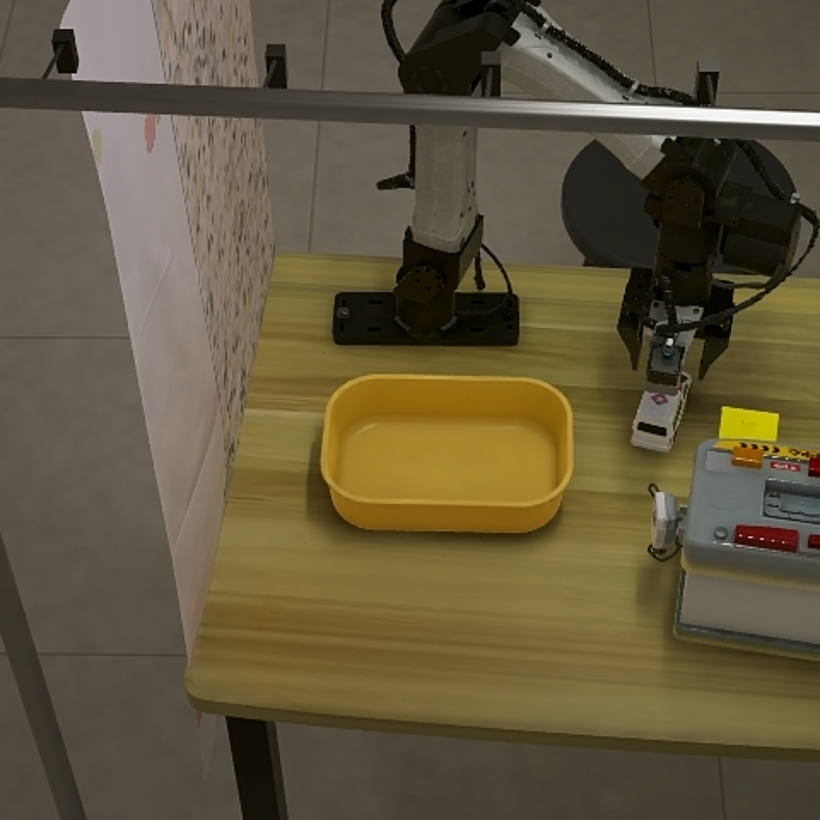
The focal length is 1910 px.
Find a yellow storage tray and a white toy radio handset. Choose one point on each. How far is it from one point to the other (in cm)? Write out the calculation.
Yellow storage tray: pixel (427, 479), depth ≈ 192.4 cm
White toy radio handset: pixel (667, 532), depth ≈ 172.7 cm
Offset across the image ≈ 21.6 cm
Depth offset = 192.4 − 172.7 = 19.7 cm
Distance = √(offset across the image² + depth offset²) = √(21.6² + 19.7²) = 29.2 cm
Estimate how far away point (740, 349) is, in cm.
203.1
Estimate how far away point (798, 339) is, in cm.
203.9
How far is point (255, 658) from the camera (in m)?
1.793
